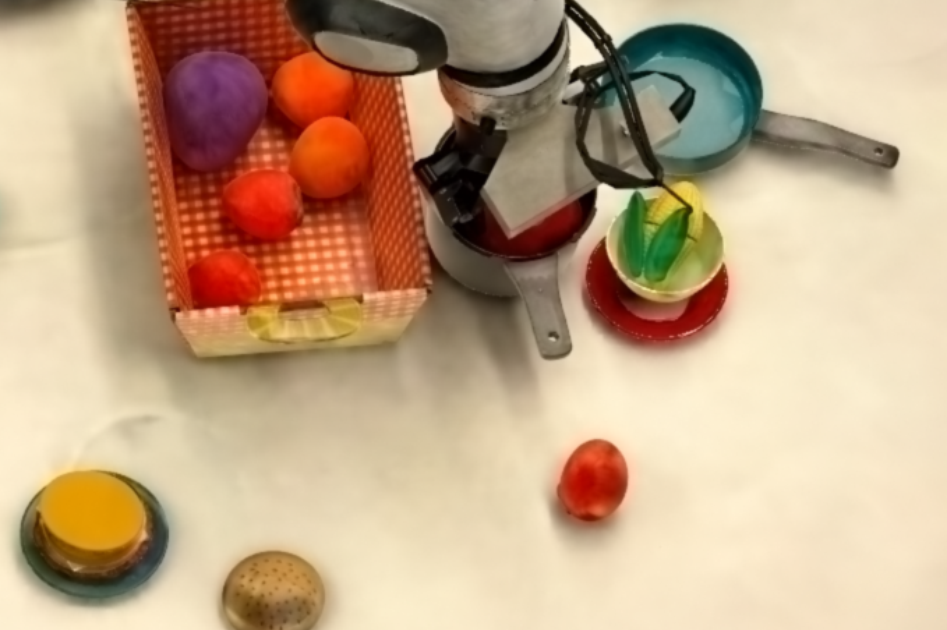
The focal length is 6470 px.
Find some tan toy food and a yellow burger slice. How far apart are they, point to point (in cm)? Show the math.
Tan toy food: pixel (258, 591), depth ≈ 432.7 cm
Yellow burger slice: pixel (103, 512), depth ≈ 433.2 cm
Gap in the image plane ≈ 11.6 cm
Depth gap = 433.2 - 432.7 = 0.5 cm
Straight-line distance = √(gap in the image plane² + depth gap²) = √(11.6² + 0.5²) = 11.6 cm
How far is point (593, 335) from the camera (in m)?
4.453
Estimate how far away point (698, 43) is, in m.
4.564
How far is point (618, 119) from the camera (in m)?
4.246
